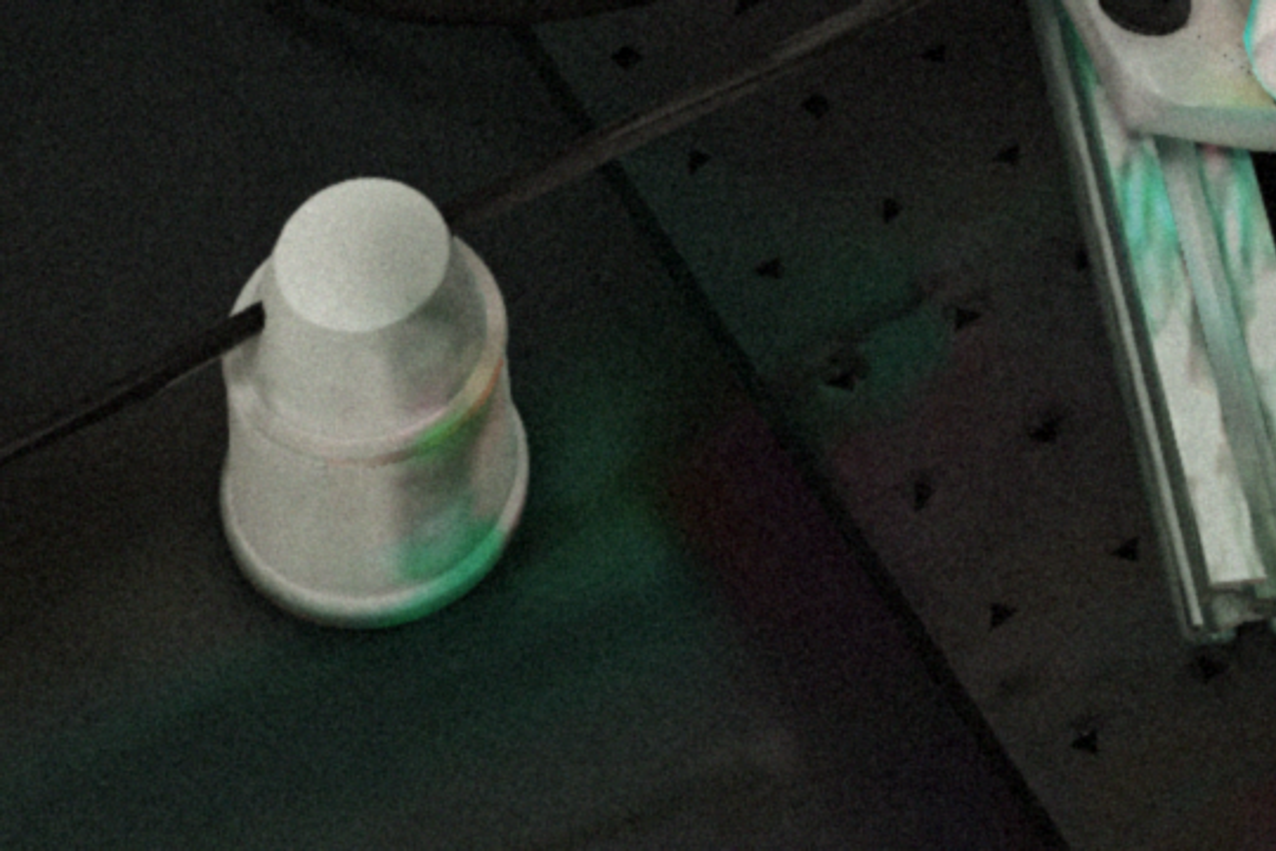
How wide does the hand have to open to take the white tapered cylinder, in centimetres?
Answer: 4.6
